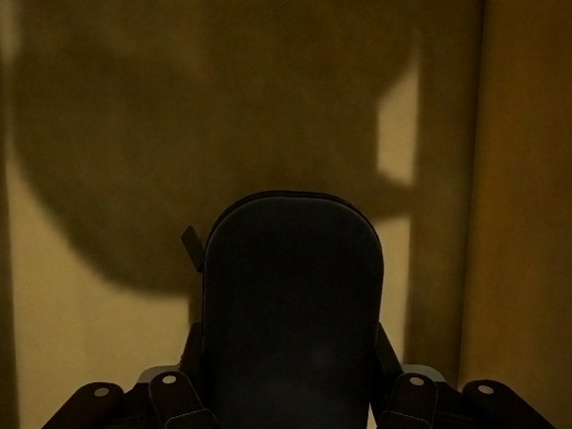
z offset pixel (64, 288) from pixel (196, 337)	68mm
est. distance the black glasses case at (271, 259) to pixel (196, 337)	44mm
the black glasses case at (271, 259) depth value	147mm
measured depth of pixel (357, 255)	150mm
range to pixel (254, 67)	220mm
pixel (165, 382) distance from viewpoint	135mm
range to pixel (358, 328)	154mm
